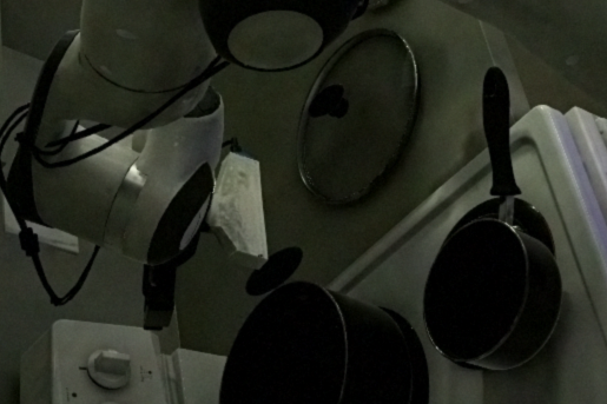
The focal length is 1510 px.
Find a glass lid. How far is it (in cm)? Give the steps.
Pixel: (356, 97)
Edges: (317, 198), (399, 34)
Size in the image = √((399 - 317)² + (198 - 34)²) = 183 px
Physical size ≈ 23.1 cm
Depth = focal length · physical size / size in the image = 1510 · 23.1 / 183 = 190.6 cm
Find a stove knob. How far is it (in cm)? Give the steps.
Pixel: (106, 362)
Edges: (87, 369), (130, 369)
Size in the image = 130 - 87 = 43 px
Physical size ≈ 5.2 cm
Depth = focal length · physical size / size in the image = 1510 · 5.2 / 43 = 182.6 cm
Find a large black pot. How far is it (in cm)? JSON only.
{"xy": [242, 395], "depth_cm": 176.3}
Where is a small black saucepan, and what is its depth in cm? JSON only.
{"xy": [493, 290], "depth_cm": 159.8}
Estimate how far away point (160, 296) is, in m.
1.57
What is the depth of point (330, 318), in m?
1.79
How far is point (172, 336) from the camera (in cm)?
206.8
